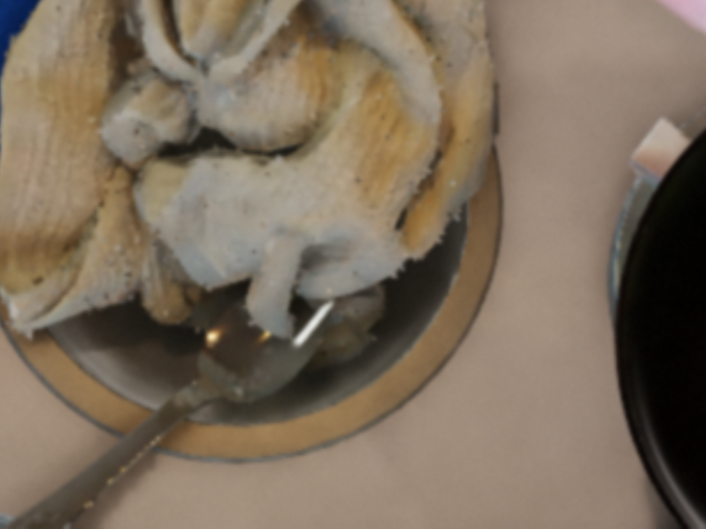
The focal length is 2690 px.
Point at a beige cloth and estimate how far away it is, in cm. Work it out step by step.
Pixel: (67, 228)
Endpoints: (0, 131), (492, 64)
Size in pixels = √((492 - 0)² + (131 - 64)²) = 497 px
True size ≈ 15.3 cm
Distance = focal length · true size / size in pixels = 2690 · 15.3 / 497 = 82.8 cm
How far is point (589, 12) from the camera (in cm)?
88.5
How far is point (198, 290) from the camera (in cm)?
87.0
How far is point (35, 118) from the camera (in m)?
0.826
